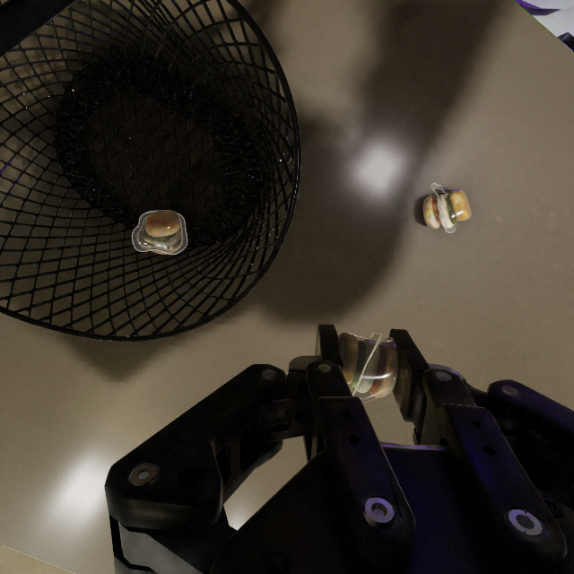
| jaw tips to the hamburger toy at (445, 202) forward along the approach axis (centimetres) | 11.0 |
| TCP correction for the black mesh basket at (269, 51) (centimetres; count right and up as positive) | [-4.1, 12.3] |
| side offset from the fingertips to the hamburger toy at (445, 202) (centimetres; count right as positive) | 7.1 |
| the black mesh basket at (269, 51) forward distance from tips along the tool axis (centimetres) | 1.9 |
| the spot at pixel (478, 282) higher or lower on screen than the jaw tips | higher |
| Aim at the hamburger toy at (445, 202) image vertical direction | up |
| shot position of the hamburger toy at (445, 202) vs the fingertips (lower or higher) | higher |
